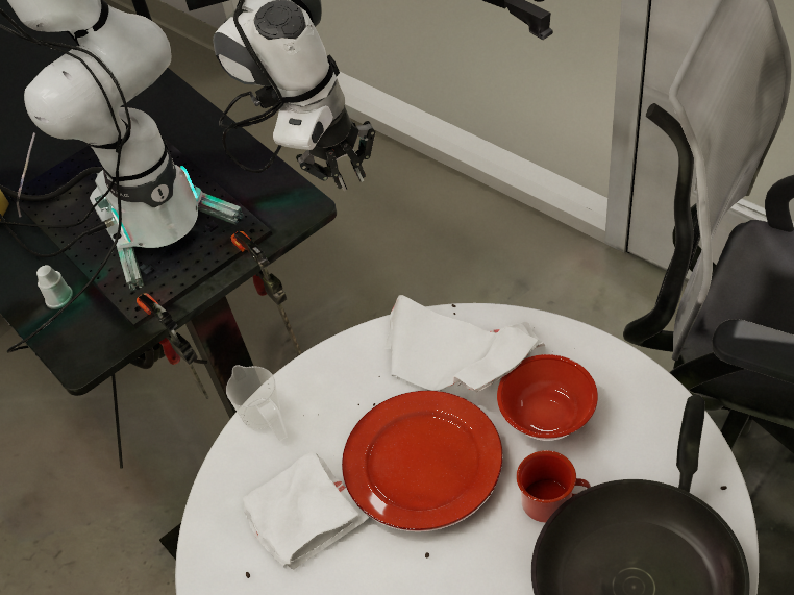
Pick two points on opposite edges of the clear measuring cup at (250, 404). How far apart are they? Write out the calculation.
True size ≈ 7.3 cm
Edges: (235, 408), (278, 398)
Apparent size = √((278 − 235)² + (408 − 398)²) = 44 px
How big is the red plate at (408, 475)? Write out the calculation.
True size ≈ 26.2 cm
Edges: (342, 461), (502, 461)
Apparent size = 502 − 342 = 160 px
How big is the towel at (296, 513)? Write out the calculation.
True size ≈ 16.0 cm
Edges: (258, 540), (341, 483)
Apparent size = √((341 − 258)² + (540 − 483)²) = 101 px
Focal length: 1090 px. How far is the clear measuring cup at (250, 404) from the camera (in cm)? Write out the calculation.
Depth = focal length × true size ÷ apparent size = 1090 × 7.3 ÷ 44 = 180.8 cm
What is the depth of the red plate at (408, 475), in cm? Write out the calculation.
Depth = focal length × true size ÷ apparent size = 1090 × 26.2 ÷ 160 = 178.5 cm
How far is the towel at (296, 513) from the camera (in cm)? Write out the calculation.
Depth = focal length × true size ÷ apparent size = 1090 × 16.0 ÷ 101 = 172.7 cm
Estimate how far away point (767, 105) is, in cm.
210.5
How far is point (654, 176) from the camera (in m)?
2.709
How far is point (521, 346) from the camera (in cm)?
182.7
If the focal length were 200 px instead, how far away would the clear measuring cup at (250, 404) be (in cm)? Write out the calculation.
Depth = focal length × true size ÷ apparent size = 200 × 7.3 ÷ 44 = 33.2 cm
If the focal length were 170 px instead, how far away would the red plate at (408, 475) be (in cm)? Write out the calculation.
Depth = focal length × true size ÷ apparent size = 170 × 26.2 ÷ 160 = 27.8 cm
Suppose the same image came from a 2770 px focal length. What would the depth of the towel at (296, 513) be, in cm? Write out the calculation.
Depth = focal length × true size ÷ apparent size = 2770 × 16.0 ÷ 101 = 438.8 cm
